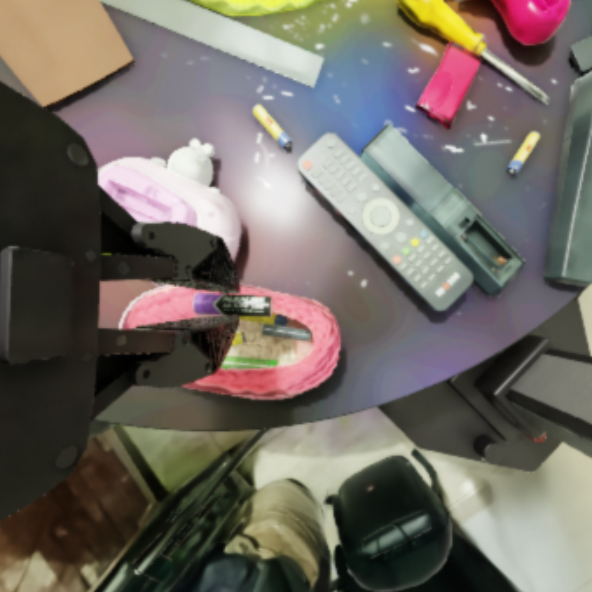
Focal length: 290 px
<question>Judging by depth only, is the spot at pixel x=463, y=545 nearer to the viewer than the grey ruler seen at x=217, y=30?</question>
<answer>No</answer>
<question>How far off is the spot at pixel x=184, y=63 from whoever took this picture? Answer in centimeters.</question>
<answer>Looks like 29.5 cm.</answer>
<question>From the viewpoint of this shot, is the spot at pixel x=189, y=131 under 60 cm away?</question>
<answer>Yes</answer>
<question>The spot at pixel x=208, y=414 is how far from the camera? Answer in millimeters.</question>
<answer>Estimated at 282 mm.</answer>
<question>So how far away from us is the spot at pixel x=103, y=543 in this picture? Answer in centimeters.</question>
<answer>Approximately 81.0 cm.</answer>
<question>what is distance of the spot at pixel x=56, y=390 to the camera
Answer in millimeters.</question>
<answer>About 70 mm from the camera.</answer>
